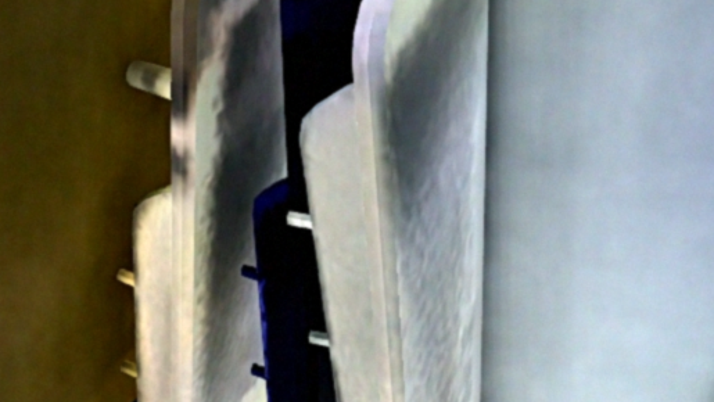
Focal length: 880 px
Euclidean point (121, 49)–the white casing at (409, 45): 40 millimetres
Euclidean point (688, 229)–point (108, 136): 79 millimetres
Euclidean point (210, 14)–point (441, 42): 28 millimetres
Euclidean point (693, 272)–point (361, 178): 51 millimetres
